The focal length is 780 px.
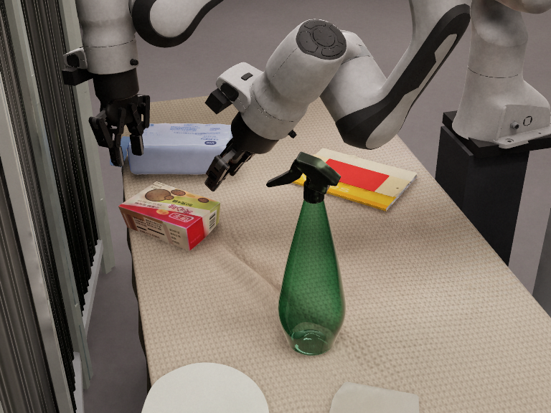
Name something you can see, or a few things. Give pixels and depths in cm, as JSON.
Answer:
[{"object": "clear green spray bottle", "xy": [316, 330], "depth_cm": 108.2}, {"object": "red strip", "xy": [370, 176], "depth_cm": 153.2}, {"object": "booklet", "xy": [350, 193], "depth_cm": 148.5}]

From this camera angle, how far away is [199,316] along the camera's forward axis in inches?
47.42

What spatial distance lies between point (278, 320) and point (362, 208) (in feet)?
1.156

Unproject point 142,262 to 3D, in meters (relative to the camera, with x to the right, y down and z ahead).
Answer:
(-0.224, 0.095, 1.322)

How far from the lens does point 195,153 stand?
1530 mm

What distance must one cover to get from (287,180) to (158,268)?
0.387 metres

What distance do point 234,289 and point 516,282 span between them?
45.5 centimetres

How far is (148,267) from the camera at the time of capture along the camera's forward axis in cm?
131.0

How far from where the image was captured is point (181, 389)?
1.069 metres

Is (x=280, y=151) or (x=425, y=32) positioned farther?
(x=280, y=151)

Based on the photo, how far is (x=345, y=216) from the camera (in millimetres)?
1436

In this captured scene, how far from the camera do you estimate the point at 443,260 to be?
1318 millimetres

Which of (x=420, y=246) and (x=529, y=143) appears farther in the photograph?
(x=529, y=143)

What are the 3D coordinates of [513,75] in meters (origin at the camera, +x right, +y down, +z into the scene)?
(0.475, -0.262, 1.568)

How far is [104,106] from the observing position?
4.368 feet

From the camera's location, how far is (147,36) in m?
1.217

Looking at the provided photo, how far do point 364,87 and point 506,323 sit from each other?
0.419 m

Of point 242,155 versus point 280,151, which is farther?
point 280,151
